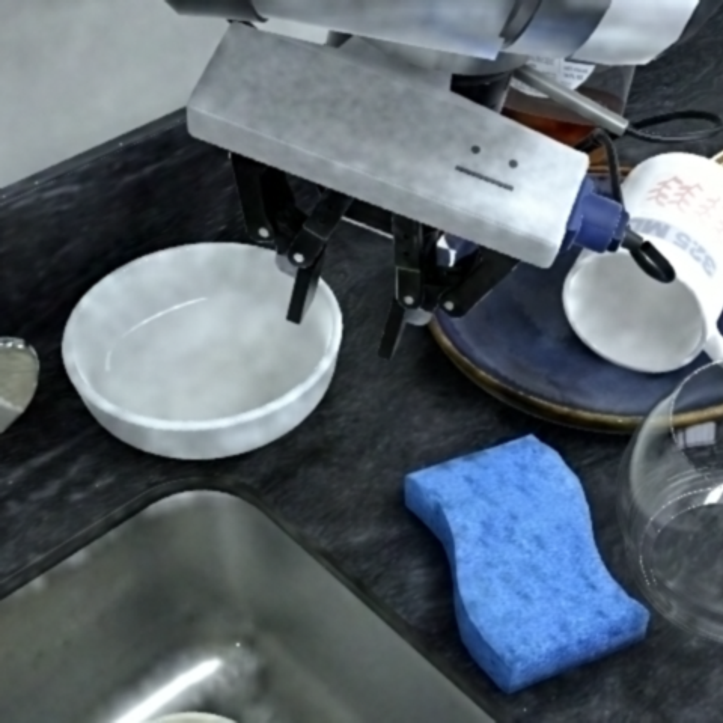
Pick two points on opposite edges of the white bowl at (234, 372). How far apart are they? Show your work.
Physical span ≈ 13.5 cm
Edges: (62, 350), (338, 350)
Span in the image = 338 - 62 = 276 px
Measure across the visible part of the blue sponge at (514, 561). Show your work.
Physical span ≈ 7.1 cm
Edges: (453, 587), (591, 529)
Span in the image = √((591 - 453)² + (587 - 529)²) = 150 px
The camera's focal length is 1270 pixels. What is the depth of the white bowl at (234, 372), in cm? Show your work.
Depth = focal length · physical span / span in the image = 1270 · 13.5 / 276 = 62.1 cm
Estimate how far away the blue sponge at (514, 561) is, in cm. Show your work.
Depth = focal length · physical span / span in the image = 1270 · 7.1 / 150 = 60.1 cm
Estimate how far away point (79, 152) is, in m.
0.66
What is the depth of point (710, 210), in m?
0.66
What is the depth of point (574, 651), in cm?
54.7
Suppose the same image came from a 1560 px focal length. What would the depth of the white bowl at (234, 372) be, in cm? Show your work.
Depth = focal length · physical span / span in the image = 1560 · 13.5 / 276 = 76.3 cm
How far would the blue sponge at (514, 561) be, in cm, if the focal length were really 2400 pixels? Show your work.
Depth = focal length · physical span / span in the image = 2400 · 7.1 / 150 = 113.6 cm
